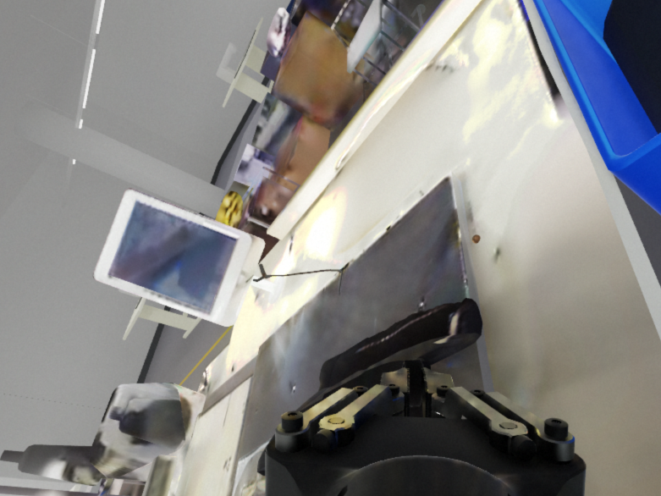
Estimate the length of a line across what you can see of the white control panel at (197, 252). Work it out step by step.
Actual span ≈ 15.2 cm
Endpoints: (176, 309), (211, 219)
Span in the image = √((211 - 176)² + (309 - 219)²) = 97 px
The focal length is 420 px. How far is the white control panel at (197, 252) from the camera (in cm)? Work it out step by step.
Distance = focal length · actual span / span in the image = 420 · 15.2 / 97 = 65.8 cm
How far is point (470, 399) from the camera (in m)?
0.145
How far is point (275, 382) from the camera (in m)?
0.599
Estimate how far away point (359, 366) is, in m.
0.387
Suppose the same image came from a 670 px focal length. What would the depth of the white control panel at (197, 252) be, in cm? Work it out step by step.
Distance = focal length · actual span / span in the image = 670 · 15.2 / 97 = 105.0 cm
